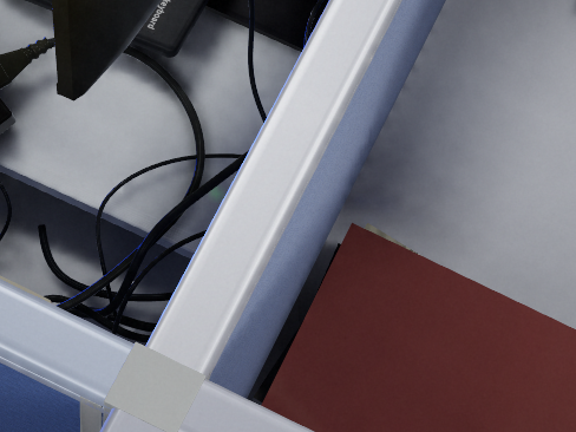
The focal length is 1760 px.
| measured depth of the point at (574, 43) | 1.4 m |
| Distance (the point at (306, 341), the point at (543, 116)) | 0.3 m |
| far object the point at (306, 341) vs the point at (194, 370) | The point at (306, 341) |
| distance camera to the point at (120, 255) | 1.3 m |
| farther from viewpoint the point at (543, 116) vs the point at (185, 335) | The point at (543, 116) |
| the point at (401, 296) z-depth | 1.3 m |
